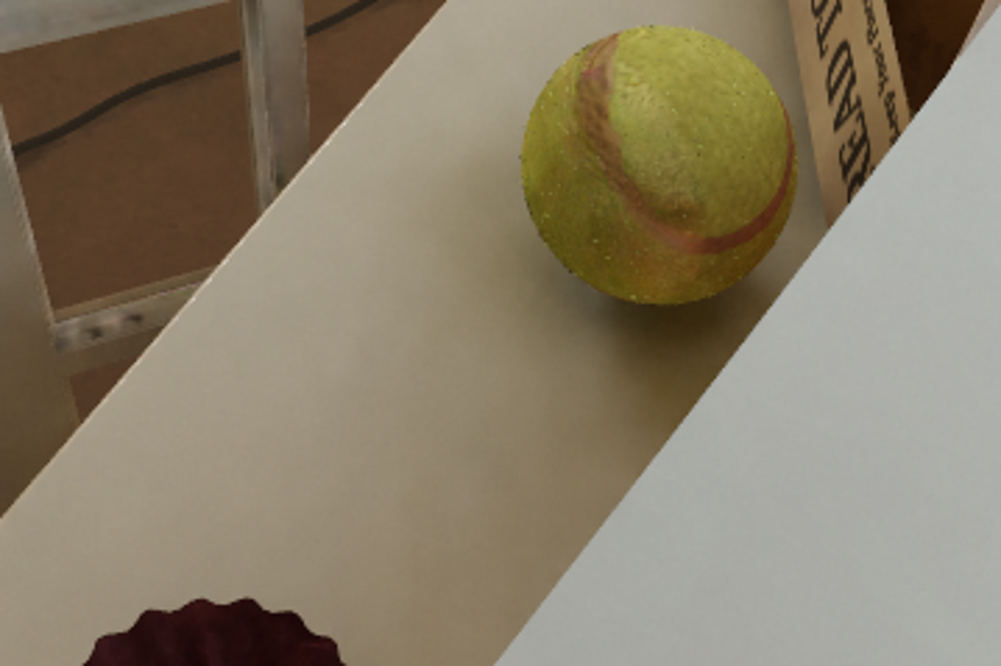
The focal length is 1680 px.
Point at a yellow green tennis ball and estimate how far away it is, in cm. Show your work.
Pixel: (612, 196)
Opposite edges: (658, 25), (658, 303)
Size in the image = 303 - 25 = 278 px
Actual size ≈ 6.1 cm
Distance = focal length * actual size / size in the image = 1680 * 6.1 / 278 = 36.9 cm
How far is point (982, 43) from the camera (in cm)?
28.2
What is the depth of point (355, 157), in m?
0.420
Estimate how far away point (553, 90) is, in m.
0.369
